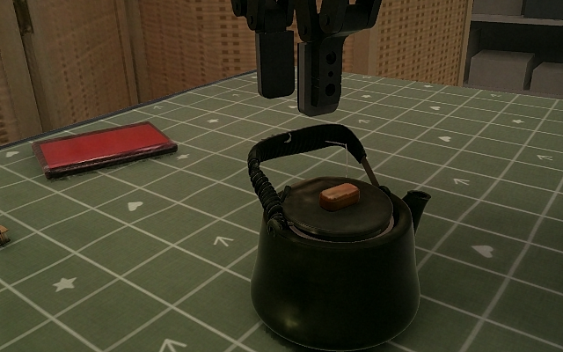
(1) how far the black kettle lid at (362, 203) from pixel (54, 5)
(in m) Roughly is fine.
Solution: 0.62
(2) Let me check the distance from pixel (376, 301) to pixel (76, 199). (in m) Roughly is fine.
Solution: 0.28
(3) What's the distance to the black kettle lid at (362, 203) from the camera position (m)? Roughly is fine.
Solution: 0.26
